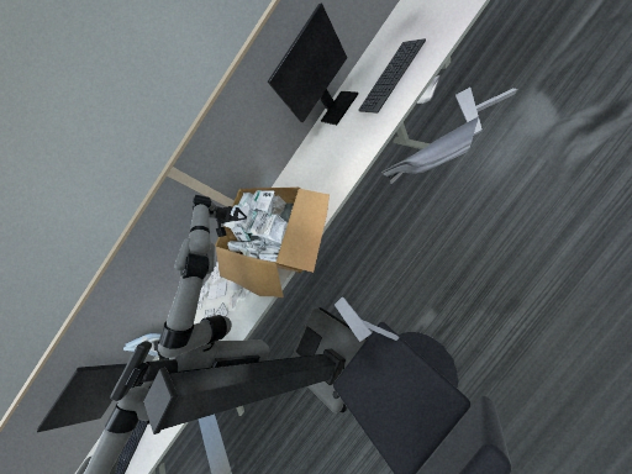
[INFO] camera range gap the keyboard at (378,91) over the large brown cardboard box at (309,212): 24.0 cm
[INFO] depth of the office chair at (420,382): 94.5 cm
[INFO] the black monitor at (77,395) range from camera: 125.0 cm
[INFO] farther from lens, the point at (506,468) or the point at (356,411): the point at (356,411)
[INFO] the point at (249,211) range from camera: 114.5 cm
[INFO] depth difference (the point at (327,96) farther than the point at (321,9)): 26.8 cm
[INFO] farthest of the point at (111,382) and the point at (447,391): the point at (111,382)
